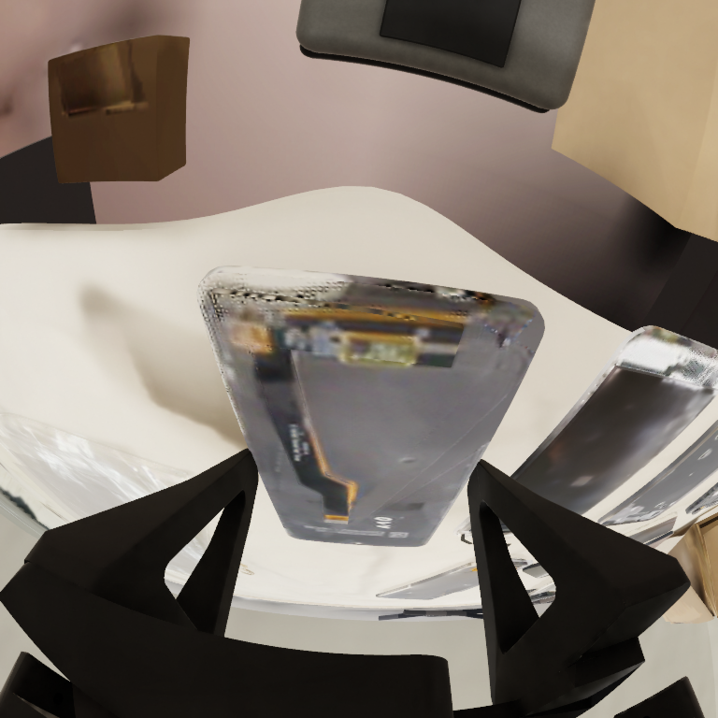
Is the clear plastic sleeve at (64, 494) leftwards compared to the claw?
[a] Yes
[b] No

[a] Yes

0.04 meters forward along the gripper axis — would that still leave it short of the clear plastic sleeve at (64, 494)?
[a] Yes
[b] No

[b] No

